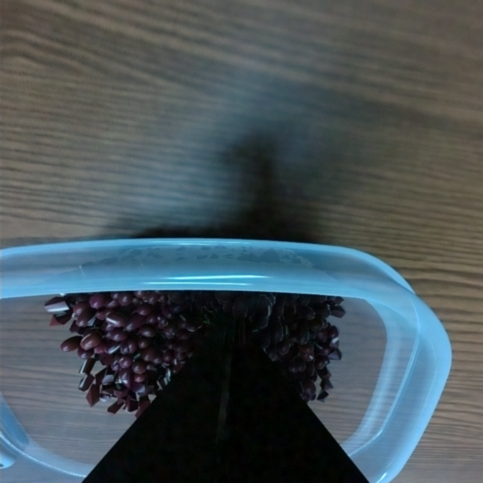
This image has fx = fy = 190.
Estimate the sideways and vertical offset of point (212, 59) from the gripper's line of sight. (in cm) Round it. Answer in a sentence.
To center point (212, 59) on the tool axis, the gripper moves 1 centimeter left and 12 centimeters up.
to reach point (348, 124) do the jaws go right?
yes
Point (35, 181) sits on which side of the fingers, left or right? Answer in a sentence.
Compared with the jaws, point (35, 181) is off to the left.
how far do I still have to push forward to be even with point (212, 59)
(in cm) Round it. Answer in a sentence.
Projected onto the approach axis, the distance from the fingertips to point (212, 59) comes to 4 centimeters.
